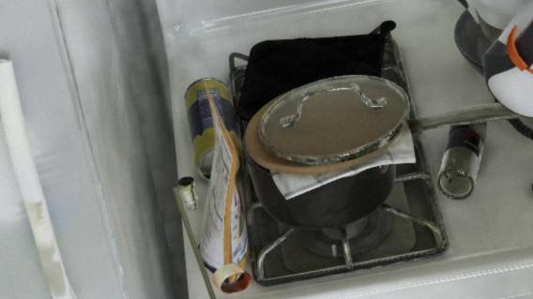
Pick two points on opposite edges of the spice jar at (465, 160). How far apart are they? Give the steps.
Actual size ≈ 4.1 cm
Edges: (444, 155), (479, 163)
Size in pixels = √((479 − 444)² + (163 − 155)²) = 36 px
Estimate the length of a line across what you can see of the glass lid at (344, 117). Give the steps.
Actual size ≈ 16.8 cm
Edges: (259, 135), (409, 105)
Size in pixels = √((409 − 259)² + (135 − 105)²) = 153 px
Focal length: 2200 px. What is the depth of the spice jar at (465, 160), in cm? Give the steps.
Distance = focal length × actual size ÷ size in pixels = 2200 × 4.1 ÷ 36 = 250.6 cm
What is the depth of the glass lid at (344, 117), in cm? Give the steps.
Distance = focal length × actual size ÷ size in pixels = 2200 × 16.8 ÷ 153 = 241.6 cm
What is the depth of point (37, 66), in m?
2.083
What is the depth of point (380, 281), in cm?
238.2
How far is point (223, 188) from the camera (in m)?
2.382
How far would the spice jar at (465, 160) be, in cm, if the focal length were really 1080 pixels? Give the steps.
Distance = focal length × actual size ÷ size in pixels = 1080 × 4.1 ÷ 36 = 123.0 cm
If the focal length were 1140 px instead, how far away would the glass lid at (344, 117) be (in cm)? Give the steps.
Distance = focal length × actual size ÷ size in pixels = 1140 × 16.8 ÷ 153 = 125.2 cm
